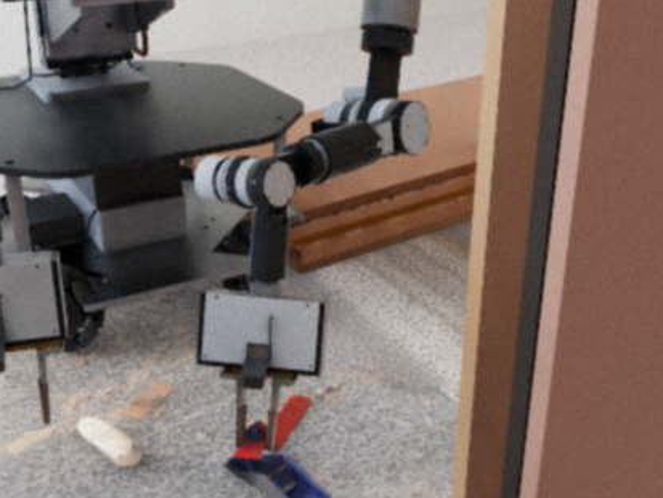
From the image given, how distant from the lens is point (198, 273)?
1.240 m

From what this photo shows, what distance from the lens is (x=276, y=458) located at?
3.423 feet

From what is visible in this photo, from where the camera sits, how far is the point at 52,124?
1249mm

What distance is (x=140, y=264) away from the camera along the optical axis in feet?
4.156

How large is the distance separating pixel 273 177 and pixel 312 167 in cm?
9.9

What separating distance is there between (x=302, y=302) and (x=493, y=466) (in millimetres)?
299

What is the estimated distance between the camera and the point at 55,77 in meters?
1.429

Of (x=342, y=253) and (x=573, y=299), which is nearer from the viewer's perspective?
(x=573, y=299)

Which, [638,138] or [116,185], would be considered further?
[116,185]

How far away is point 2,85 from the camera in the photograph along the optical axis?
144.1cm

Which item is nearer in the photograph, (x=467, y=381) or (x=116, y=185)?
(x=467, y=381)

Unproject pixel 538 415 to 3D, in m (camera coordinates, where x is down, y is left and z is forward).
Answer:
(0.132, -0.164, 0.709)

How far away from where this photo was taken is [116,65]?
146.7 cm

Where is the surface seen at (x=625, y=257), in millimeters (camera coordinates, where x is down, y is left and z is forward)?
(7, -222, 675)

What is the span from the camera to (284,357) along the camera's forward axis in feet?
3.255

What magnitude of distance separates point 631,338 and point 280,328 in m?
0.405

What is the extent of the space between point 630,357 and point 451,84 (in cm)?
157.3
